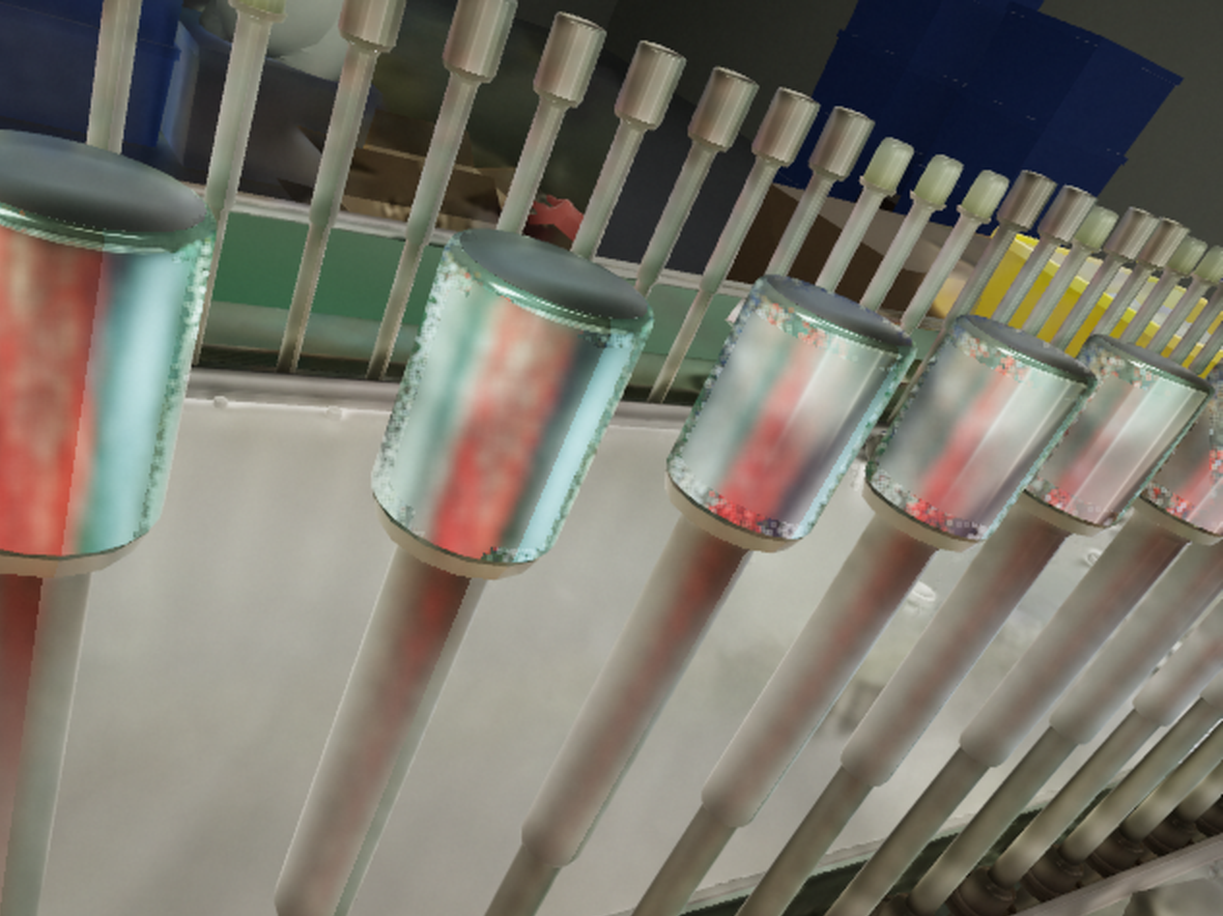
Measured across, the cap seen at 793,443 comes to 0.025 m.
Measured from the camera, the cap seen at 793,443 is 0.149 m away.
The estimated length of the cap seen at 793,443 is 0.036 m.
